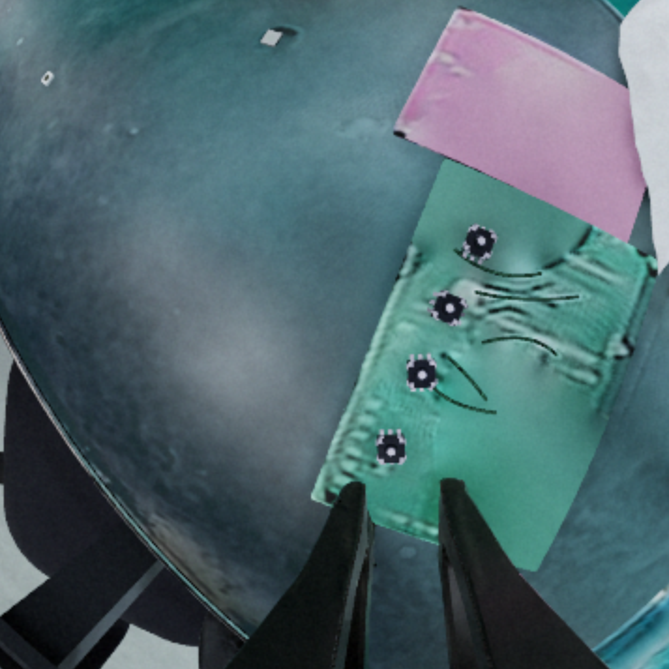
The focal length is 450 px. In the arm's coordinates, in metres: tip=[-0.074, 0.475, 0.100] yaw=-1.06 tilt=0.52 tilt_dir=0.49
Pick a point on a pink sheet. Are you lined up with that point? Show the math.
Pink sheet: at (491, 102)
Going straight down, the gripper lands at: (400, 463)
Error right in the picture ~ 0.031 m
Error up in the picture ~ 0.105 m
Picture right, in the arm's axes = (cos(yaw), sin(yaw)) = (cos(-1.06), sin(-1.06)) = (0.489, -0.872)
Picture up, in the arm's axes = (-sin(yaw), cos(yaw)) = (0.872, 0.489)
Move = error right * picture right + error up * picture up = 0.031 * (0.489, -0.872) + 0.105 * (0.872, 0.489) = (0.107, 0.024) m
New position = tip + move = (-0.074, 0.475) + (0.107, 0.024) = (0.033, 0.499) m
Distance to move = sqrt(0.107**2 + 0.024**2) = 0.110 m
Lined up (within 0.02 m)? 0.110 >= 0.02, so no
